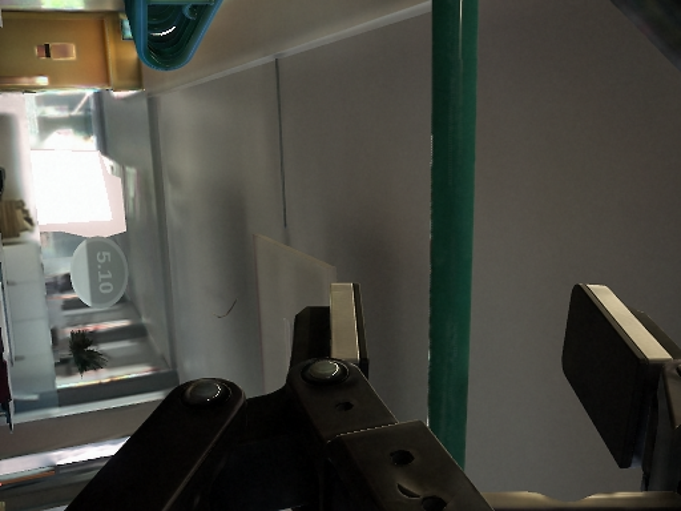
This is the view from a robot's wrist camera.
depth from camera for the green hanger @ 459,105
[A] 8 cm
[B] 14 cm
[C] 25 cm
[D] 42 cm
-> B
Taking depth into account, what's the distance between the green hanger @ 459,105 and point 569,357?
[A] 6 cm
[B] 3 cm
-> A
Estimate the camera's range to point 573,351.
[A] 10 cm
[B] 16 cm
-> B
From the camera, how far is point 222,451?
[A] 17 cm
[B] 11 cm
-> B
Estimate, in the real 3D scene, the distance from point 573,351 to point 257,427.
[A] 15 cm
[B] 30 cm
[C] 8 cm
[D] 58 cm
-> C
